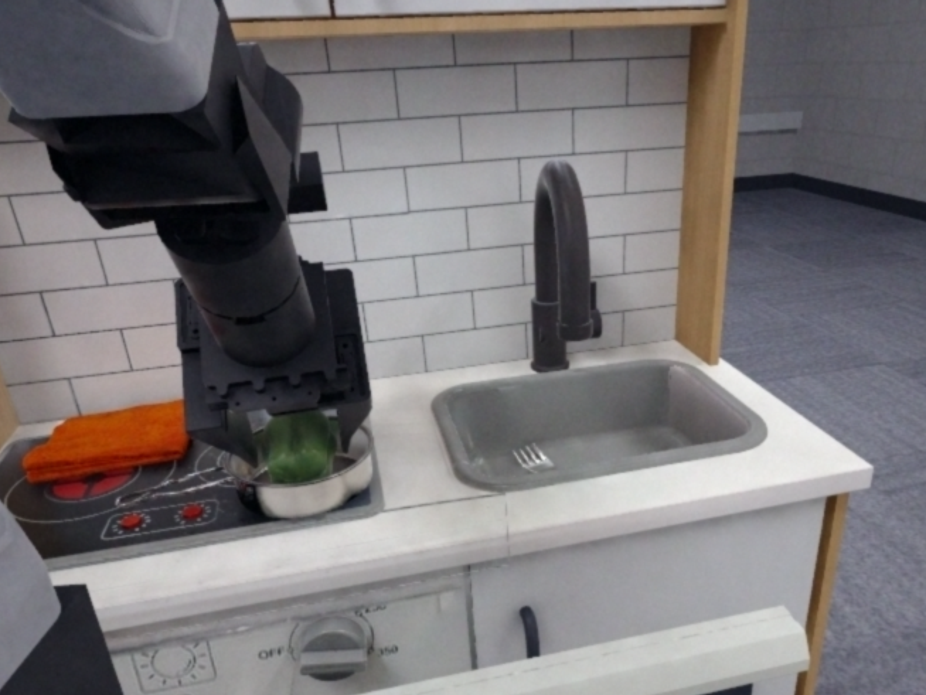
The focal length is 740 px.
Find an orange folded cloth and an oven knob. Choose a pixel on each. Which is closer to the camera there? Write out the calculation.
Orange folded cloth: pixel (142, 429), depth ≈ 57.7 cm
Oven knob: pixel (317, 657), depth ≈ 44.1 cm
Depths: 44.1 < 57.7
Answer: oven knob
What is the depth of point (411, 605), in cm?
46.6
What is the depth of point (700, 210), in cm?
65.7
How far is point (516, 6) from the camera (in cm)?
52.9
